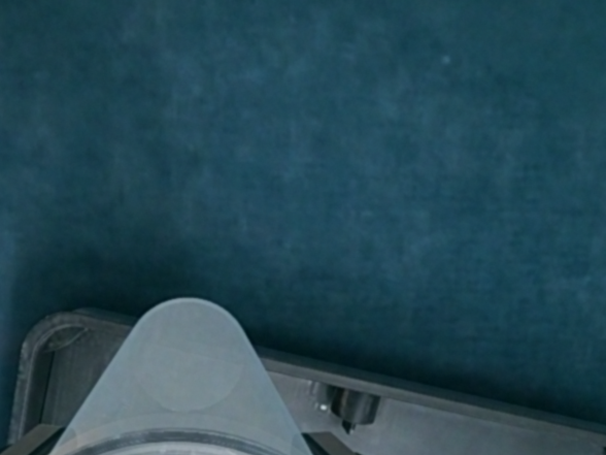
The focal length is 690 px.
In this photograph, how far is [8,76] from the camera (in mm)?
285

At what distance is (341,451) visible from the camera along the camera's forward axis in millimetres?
131

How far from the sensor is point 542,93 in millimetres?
321

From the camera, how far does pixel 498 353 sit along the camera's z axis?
0.329 meters

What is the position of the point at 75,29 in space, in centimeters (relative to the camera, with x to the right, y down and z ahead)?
(-9.5, -8.1, 28.8)

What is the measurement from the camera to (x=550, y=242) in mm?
328

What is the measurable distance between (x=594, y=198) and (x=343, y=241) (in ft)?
0.353

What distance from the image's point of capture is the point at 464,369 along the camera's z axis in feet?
1.073

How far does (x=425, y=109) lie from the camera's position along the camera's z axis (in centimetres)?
31.4

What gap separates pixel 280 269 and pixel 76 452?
0.742ft

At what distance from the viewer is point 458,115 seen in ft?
1.037

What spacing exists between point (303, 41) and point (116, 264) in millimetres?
122

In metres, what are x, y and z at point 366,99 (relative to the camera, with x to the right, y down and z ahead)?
(0.024, -0.052, 0.310)

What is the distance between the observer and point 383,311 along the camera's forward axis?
319mm

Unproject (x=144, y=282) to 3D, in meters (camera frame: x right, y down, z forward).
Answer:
(-0.071, 0.024, 0.301)
